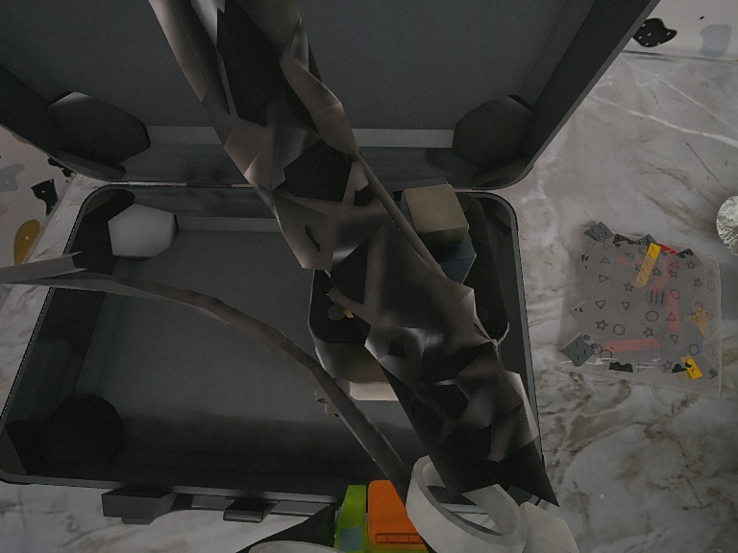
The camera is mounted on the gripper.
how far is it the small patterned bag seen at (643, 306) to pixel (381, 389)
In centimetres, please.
27.7
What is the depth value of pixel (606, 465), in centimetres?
23.7
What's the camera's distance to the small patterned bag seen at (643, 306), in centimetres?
25.3
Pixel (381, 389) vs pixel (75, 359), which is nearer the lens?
pixel (381, 389)
